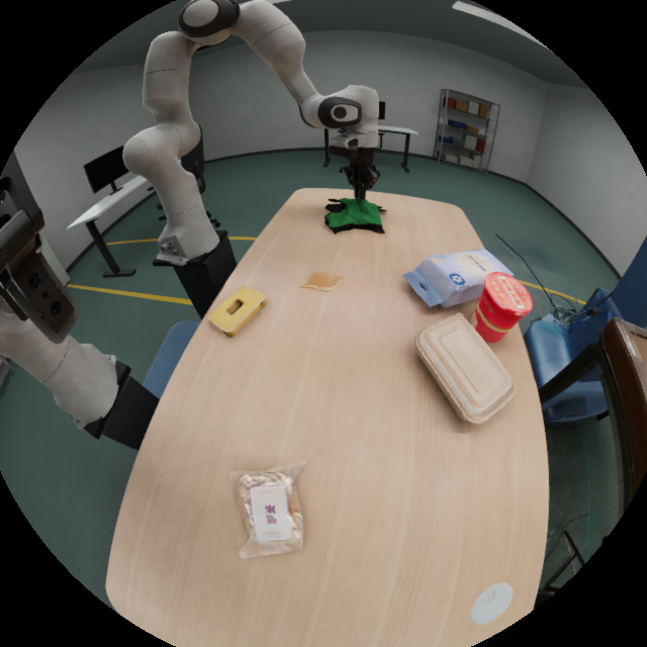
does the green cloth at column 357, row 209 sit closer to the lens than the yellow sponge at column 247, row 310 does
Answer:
no
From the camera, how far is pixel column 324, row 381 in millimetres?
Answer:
Close to 382 millimetres.
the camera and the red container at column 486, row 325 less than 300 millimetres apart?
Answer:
no
